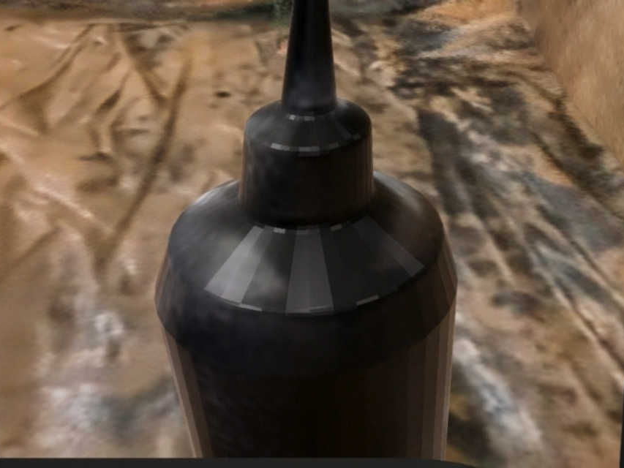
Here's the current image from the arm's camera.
Point (366, 330) lies at a distance from the black bottle located at (317, 323) of about 8 millimetres.
The black bottle located at (317, 323) has a depth from the camera of 119 millimetres.
Point (366, 330) lies at roughly 121 millimetres from the camera.
